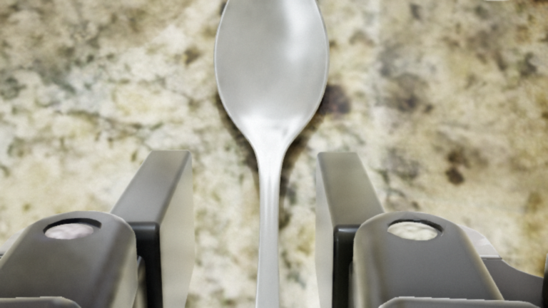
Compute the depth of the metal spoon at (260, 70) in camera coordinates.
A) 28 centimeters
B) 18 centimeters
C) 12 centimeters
B) 18 centimeters
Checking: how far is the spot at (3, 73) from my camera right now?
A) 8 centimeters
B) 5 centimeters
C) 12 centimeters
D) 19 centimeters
D) 19 centimeters
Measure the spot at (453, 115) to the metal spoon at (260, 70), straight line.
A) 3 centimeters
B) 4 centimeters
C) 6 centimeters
C) 6 centimeters
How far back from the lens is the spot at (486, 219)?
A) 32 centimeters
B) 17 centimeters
B) 17 centimeters
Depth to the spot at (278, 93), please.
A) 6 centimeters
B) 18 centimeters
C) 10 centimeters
B) 18 centimeters
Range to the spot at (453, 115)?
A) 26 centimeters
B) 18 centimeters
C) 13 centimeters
B) 18 centimeters
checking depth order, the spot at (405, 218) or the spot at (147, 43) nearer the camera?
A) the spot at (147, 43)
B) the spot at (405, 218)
B) the spot at (405, 218)
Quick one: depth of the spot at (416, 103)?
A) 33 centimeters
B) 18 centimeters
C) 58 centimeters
B) 18 centimeters
